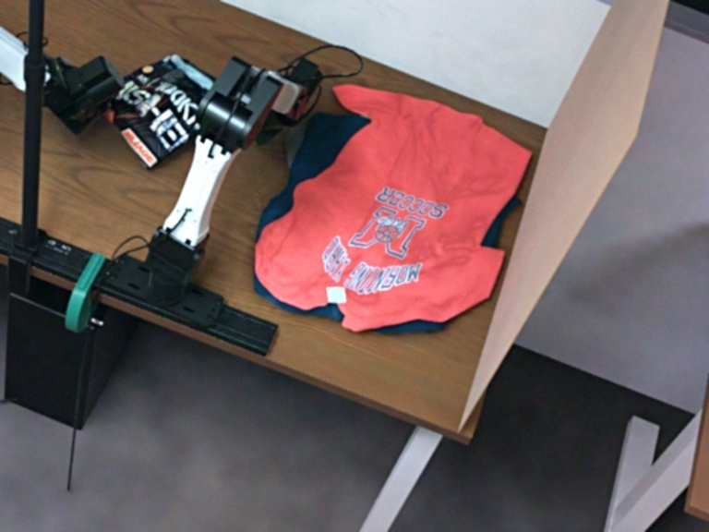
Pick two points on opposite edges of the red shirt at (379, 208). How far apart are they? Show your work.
Actual size: about 40.3 cm
Endpoints: (308, 180), (503, 258)
Size in pixels = sqrt((503 - 308)^2 + (258 - 180)^2) = 210 px
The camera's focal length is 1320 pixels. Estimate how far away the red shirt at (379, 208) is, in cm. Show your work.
Distance = focal length * actual size / size in pixels = 1320 * 40.3 / 210 = 253.3 cm
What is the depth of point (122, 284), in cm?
228.8
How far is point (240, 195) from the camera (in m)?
2.503
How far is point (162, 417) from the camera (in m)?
3.021
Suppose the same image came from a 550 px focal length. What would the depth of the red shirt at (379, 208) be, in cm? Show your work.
Distance = focal length * actual size / size in pixels = 550 * 40.3 / 210 = 105.5 cm
